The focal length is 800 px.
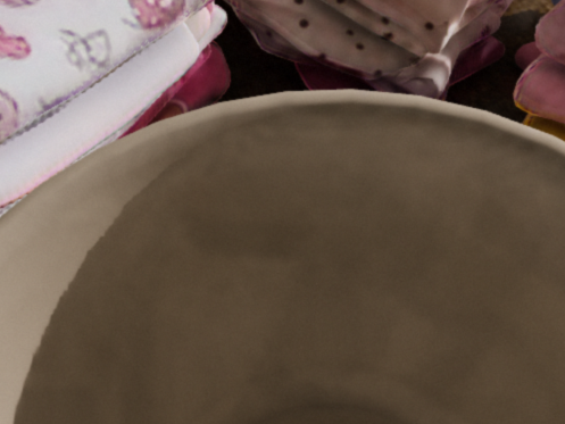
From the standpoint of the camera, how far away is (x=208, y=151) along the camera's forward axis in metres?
0.08

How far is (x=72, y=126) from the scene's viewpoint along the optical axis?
0.847ft

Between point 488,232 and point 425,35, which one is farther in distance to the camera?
point 425,35

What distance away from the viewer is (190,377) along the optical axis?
106 millimetres

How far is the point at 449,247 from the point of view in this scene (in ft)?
0.30

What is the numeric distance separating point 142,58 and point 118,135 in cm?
3.6

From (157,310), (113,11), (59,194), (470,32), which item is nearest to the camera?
(59,194)

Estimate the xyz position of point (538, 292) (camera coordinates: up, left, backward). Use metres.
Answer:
(-0.009, -0.028, -0.087)

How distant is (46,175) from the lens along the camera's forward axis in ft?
0.81

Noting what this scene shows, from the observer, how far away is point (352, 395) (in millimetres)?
113

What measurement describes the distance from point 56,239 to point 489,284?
48 millimetres

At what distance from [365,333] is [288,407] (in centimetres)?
1.7

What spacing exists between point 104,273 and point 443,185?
3.7cm

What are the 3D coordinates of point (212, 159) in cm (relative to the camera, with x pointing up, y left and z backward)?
(0.5, 0.7, -7.9)

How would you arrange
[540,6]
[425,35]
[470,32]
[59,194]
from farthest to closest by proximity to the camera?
1. [540,6]
2. [470,32]
3. [425,35]
4. [59,194]

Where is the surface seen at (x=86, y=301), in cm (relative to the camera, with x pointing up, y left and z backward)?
(-1.0, 2.1, -8.6)

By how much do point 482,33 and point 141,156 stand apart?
0.40 m

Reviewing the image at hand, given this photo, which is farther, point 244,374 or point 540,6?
point 540,6

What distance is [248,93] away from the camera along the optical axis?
408 mm

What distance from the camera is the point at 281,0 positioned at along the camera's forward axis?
1.265 feet

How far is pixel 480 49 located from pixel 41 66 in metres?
0.29

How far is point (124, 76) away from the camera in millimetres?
277

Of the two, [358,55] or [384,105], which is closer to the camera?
[384,105]
